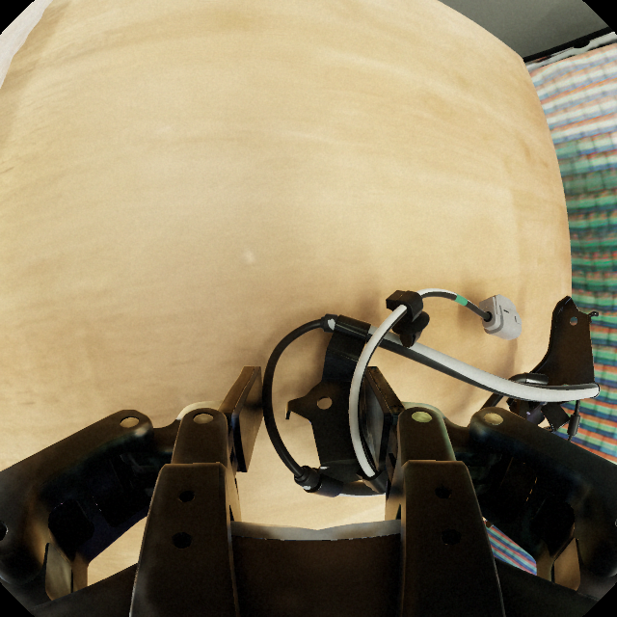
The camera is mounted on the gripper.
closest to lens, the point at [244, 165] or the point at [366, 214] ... the point at [244, 165]
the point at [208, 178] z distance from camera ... 11.5 cm
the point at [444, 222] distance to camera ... 15.9 cm
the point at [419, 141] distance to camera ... 14.9 cm
